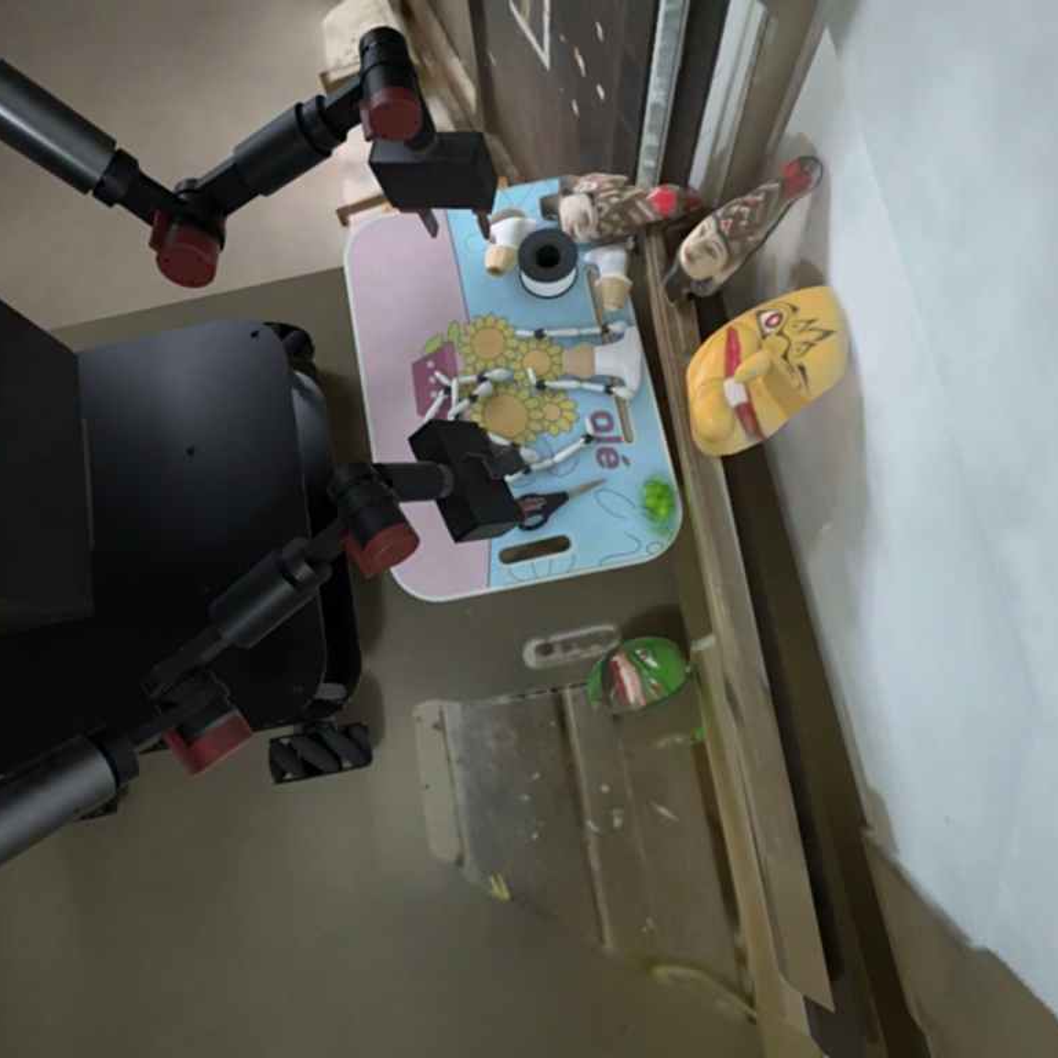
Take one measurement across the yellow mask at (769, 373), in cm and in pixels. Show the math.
Physical size ≈ 14.0 cm
Edges: (728, 323), (799, 410)
Size in the image = √((799 − 728)² + (410 − 323)²) = 112 px
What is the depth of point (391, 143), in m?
0.935
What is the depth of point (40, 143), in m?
0.750
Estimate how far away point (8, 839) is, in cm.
63.6
